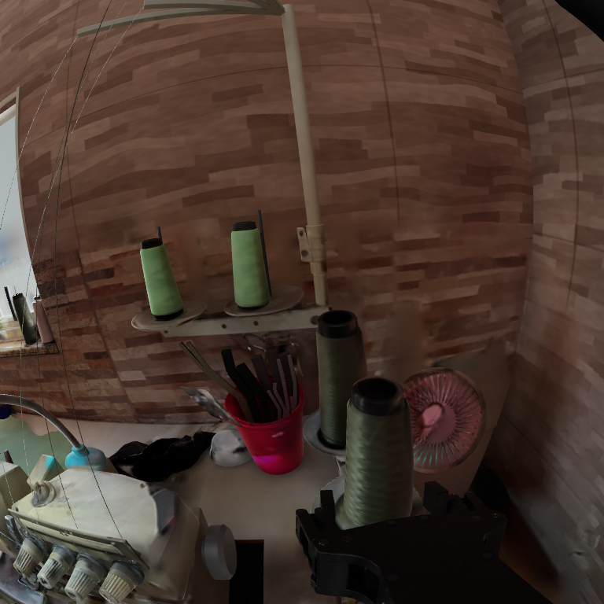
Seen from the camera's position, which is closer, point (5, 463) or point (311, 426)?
point (5, 463)

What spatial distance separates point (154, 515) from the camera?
175 mm

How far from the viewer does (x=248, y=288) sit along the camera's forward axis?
387 millimetres

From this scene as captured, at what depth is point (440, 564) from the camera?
67 mm

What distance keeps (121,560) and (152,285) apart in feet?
1.101

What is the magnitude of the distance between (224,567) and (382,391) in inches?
9.26

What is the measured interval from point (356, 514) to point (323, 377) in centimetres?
15.9

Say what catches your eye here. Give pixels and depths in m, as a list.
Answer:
- large olive thread cone (373, 415): 0.198 m
- cream thread stand (281, 307): 0.394 m
- tweezers (207, 368): 0.423 m

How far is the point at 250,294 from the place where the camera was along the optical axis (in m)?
0.389

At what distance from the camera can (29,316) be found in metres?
0.506

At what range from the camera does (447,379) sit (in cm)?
40.2

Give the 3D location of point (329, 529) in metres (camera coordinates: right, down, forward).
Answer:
(0.013, 0.105, 0.110)

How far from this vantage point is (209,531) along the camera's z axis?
0.765 ft

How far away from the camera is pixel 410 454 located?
0.210 m

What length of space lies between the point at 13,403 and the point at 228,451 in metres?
0.348

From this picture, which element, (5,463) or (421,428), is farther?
(421,428)

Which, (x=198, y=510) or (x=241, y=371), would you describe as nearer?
(x=198, y=510)

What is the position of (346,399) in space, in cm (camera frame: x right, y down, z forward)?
(5.2, 11.4, 33.2)
